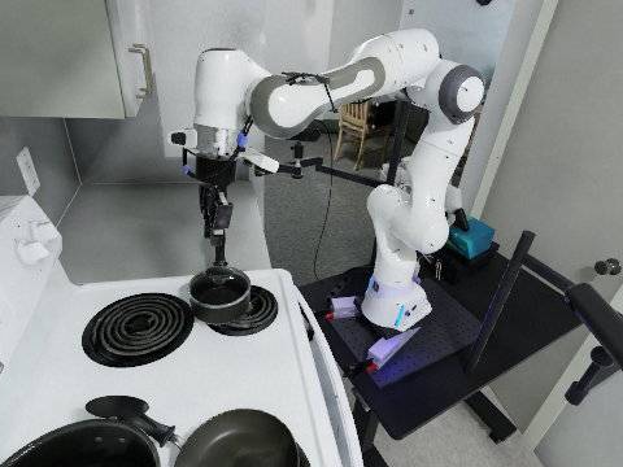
Prompt: The black saucepan at column 238, row 309 vs the white stove at column 351, row 430: how much deeper into the scene is the first, in millimeters?
Response: 127 millimeters farther.

Prompt: What is the true 3D distance from the black saucepan at column 238, row 309 to the white stove at column 351, row 430, in millimeters?
Response: Approximately 374 millimeters.

Prompt: Tell me which of the spot at column 164, row 91 and the spot at column 418, row 359 is more distant from the lens.
Response: The farther one is the spot at column 164, row 91.

